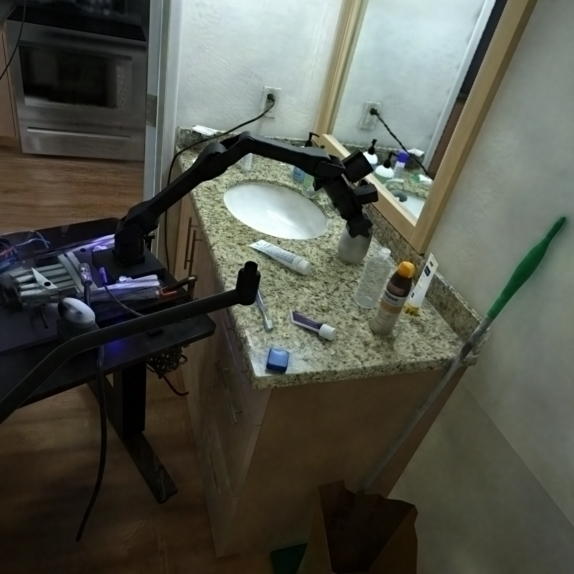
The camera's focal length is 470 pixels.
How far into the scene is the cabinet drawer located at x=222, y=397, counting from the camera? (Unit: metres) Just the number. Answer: 1.30
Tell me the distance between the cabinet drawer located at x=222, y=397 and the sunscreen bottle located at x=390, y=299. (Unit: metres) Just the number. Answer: 0.56
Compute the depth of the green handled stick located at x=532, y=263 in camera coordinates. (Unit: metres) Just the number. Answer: 0.94
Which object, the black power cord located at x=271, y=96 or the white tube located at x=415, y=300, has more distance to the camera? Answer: black power cord
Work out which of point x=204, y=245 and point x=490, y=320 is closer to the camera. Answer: point x=490, y=320
